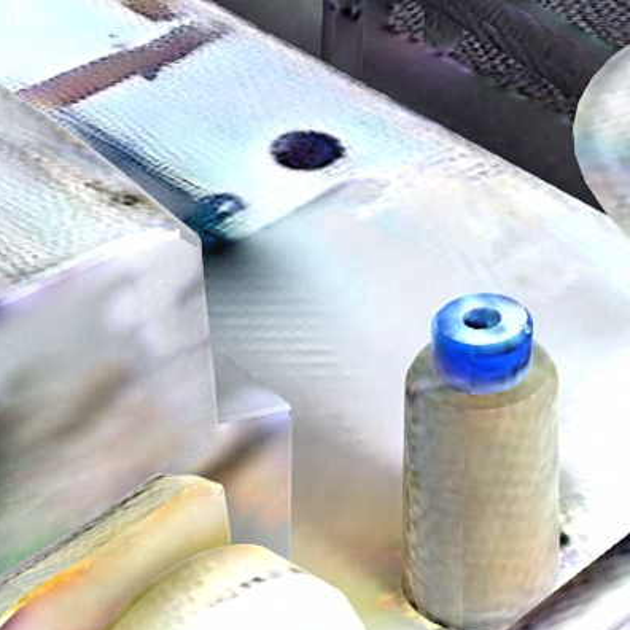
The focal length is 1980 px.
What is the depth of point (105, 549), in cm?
56.2
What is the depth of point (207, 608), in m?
0.57
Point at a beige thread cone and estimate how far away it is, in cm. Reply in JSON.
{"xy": [497, 395], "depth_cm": 64.9}
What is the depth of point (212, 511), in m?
0.59
